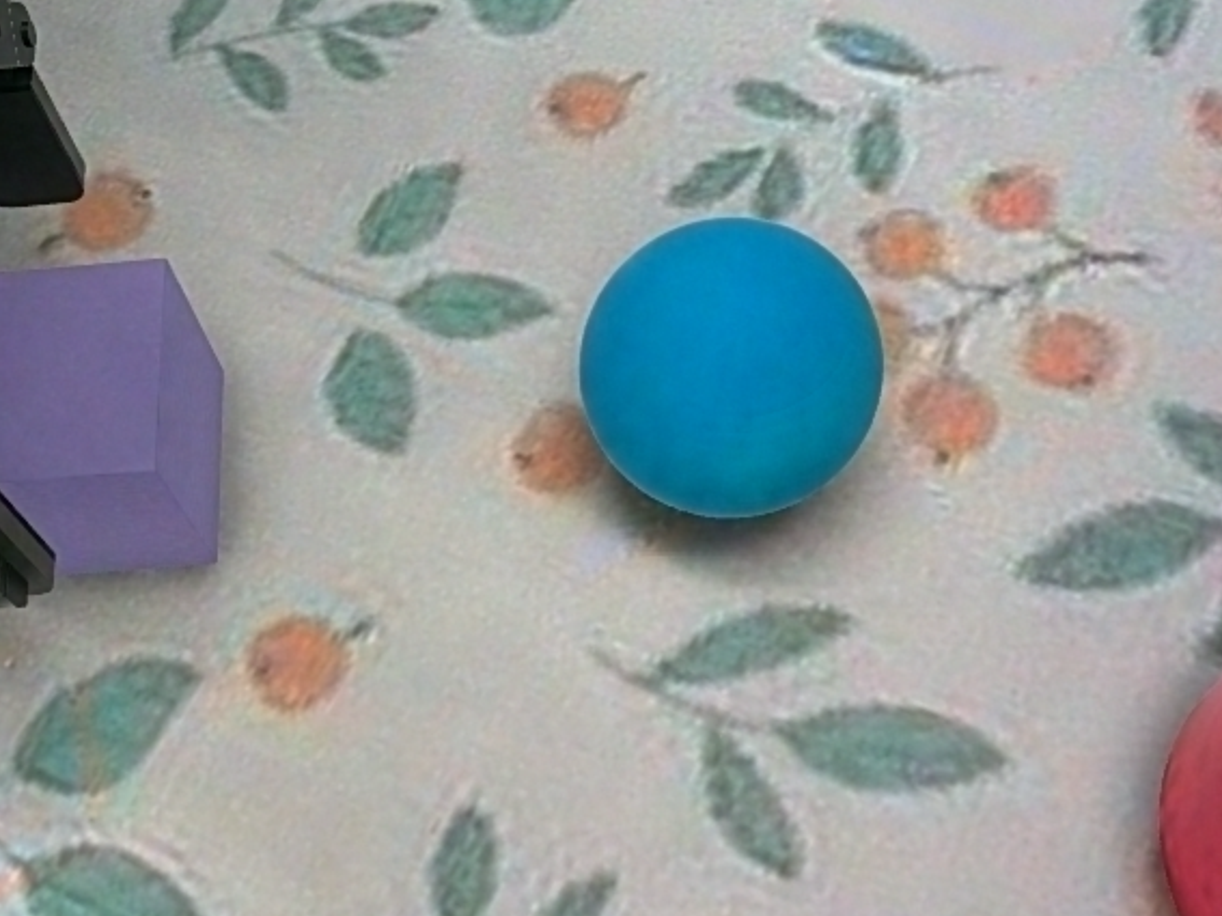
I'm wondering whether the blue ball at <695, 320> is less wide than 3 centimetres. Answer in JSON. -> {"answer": false}
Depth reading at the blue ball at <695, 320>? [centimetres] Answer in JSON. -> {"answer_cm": 30.3}
